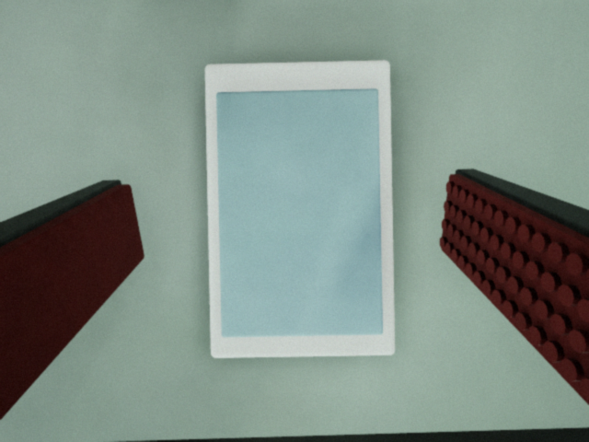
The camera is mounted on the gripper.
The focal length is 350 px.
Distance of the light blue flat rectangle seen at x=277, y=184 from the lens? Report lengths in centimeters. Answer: It's about 12.1 centimetres away.
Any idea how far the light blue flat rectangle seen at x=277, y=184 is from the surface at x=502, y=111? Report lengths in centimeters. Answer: Looks like 10.3 centimetres.
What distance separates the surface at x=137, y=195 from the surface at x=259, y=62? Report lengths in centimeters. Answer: I'd say 7.7 centimetres.
